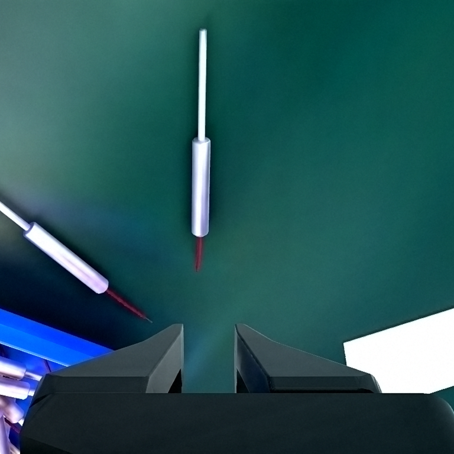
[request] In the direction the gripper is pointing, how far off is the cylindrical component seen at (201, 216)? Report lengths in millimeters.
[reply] That'd be 58 millimeters.
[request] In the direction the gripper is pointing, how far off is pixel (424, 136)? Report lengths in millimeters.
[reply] That'd be 77 millimeters.
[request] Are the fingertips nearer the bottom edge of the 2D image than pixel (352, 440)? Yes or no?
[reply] No.
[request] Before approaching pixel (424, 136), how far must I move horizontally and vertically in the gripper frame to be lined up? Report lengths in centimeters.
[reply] Move 7.6 centimeters to the right and 4.0 centimeters up.
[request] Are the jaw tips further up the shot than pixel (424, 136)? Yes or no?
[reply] No.
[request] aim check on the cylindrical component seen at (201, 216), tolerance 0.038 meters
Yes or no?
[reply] Yes
